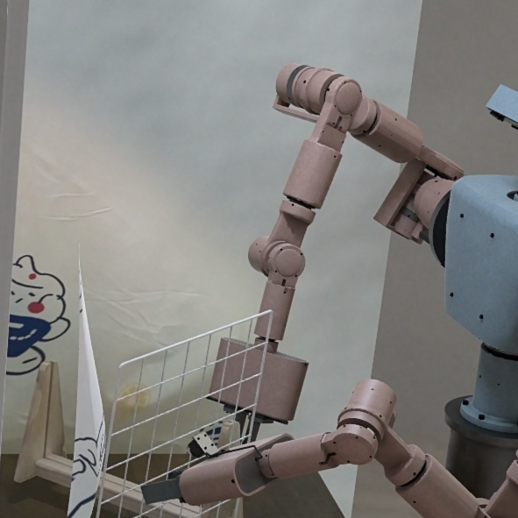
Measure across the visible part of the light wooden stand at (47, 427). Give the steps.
True size ≈ 19.6 cm
Edge pixels: (42, 478), (55, 361)
Size in the image = √((55 - 42)² + (478 - 361)²) = 118 px
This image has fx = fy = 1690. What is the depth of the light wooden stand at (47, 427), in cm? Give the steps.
Distance = focal length · true size / size in the image = 1690 · 19.6 / 118 = 280.7 cm
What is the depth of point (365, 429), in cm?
213.1
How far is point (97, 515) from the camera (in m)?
2.227
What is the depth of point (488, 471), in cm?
265.0
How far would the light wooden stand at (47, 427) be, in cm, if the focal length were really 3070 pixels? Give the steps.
Distance = focal length · true size / size in the image = 3070 · 19.6 / 118 = 509.9 cm
